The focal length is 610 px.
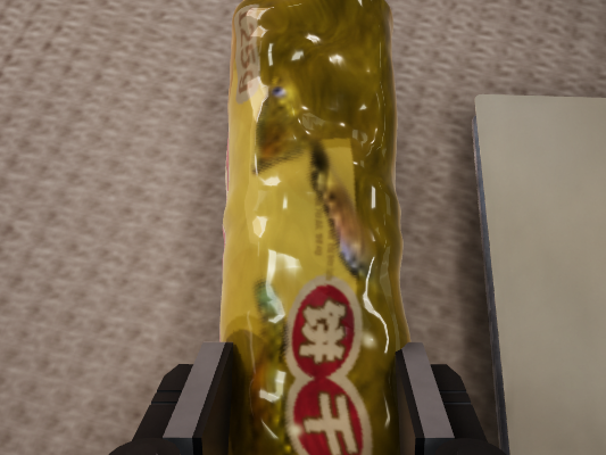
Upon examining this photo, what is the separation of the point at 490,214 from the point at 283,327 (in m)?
0.089

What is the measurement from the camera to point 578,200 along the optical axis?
0.193 metres

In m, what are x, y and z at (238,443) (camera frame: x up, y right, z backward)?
(-0.045, -0.014, -0.128)

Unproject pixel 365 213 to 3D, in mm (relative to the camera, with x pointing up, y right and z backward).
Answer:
(3, 14, -138)

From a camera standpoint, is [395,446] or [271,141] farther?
[271,141]

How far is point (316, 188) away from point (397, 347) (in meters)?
0.040

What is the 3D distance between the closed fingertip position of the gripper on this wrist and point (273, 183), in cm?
4.8

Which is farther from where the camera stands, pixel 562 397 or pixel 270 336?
pixel 562 397

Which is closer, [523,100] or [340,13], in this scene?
[340,13]

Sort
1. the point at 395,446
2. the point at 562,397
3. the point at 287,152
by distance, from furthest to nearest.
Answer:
1. the point at 562,397
2. the point at 287,152
3. the point at 395,446

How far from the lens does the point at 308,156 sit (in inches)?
5.60

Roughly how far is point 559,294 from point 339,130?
0.090 metres

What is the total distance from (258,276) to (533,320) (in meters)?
0.092

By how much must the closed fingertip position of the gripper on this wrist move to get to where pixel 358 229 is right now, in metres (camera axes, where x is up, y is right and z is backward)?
(0.036, 0.010, -0.001)

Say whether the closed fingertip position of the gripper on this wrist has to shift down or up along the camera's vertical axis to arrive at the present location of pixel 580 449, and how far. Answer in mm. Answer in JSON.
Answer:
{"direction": "down", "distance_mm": 26}

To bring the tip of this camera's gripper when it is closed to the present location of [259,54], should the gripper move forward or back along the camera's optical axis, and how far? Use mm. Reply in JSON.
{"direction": "forward", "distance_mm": 19}

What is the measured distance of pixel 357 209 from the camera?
13.8 centimetres

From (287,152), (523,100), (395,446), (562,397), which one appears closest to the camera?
(395,446)

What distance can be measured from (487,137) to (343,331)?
0.328ft

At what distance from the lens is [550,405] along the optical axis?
0.565 feet

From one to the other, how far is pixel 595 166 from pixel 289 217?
117 mm

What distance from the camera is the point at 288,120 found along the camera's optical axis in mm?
146

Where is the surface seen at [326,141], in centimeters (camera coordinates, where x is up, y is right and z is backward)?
(2.0, 0.6, -14.4)

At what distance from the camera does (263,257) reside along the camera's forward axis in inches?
5.34

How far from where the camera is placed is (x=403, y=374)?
0.396ft

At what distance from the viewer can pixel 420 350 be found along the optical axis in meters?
0.130

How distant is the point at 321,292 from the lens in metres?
0.132
